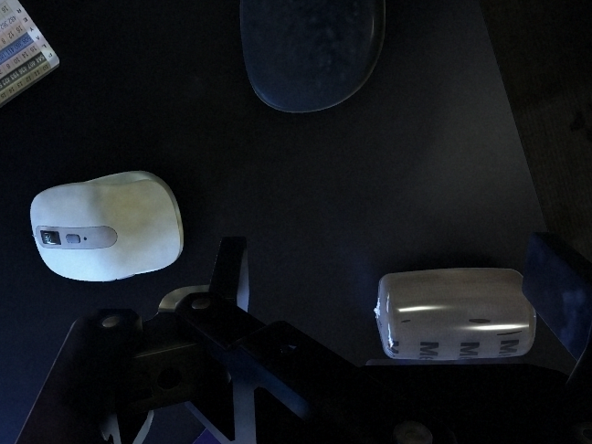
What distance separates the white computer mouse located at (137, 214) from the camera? I'd estimate 298 mm.
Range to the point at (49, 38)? 302 mm from the camera.
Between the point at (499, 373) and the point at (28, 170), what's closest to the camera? Going with the point at (499, 373).
